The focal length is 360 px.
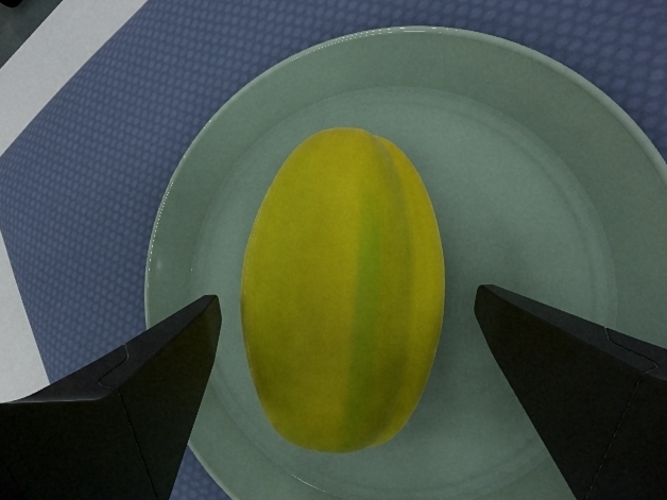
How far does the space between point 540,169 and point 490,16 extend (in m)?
0.067

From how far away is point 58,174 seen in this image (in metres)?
0.211

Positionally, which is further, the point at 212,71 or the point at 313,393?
the point at 212,71

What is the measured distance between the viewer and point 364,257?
8.8 cm

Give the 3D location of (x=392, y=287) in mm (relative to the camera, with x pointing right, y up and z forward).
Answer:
(15, -10, 91)

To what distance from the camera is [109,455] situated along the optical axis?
0.188 feet

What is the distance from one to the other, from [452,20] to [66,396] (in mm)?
181

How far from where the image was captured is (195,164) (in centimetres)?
16.1

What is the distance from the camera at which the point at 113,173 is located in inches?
7.85

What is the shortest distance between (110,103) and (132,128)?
25mm

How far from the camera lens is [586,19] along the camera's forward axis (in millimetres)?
141

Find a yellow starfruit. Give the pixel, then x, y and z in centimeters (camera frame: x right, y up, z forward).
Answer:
(335, 238), at (0.0, 0.3, 8.8)

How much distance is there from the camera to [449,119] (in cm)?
14.5

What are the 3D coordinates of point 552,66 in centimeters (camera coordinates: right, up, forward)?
(7.0, 5.9, 12.2)

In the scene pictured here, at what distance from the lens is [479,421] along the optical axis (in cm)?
13.4

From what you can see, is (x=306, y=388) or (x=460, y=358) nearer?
(x=306, y=388)

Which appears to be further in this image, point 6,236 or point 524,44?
point 6,236
